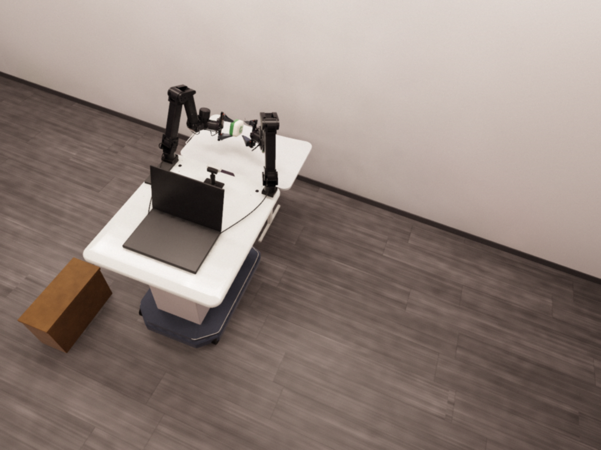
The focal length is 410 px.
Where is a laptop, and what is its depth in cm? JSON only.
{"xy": [193, 213], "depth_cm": 197.9}
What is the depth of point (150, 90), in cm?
327.2
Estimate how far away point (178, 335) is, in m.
2.316
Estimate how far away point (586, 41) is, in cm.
194.8
